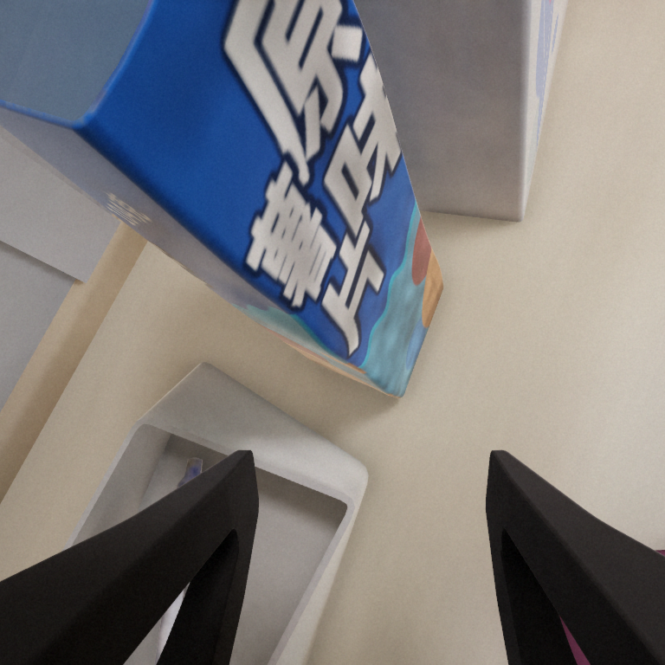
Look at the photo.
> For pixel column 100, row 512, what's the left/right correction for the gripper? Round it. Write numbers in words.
thirteen centimetres to the left
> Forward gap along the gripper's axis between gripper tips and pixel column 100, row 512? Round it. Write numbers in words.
eleven centimetres
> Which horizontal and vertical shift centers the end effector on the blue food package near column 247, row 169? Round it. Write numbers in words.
two centimetres to the left, then five centimetres up
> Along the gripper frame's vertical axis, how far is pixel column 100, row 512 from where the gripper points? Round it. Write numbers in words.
eleven centimetres down
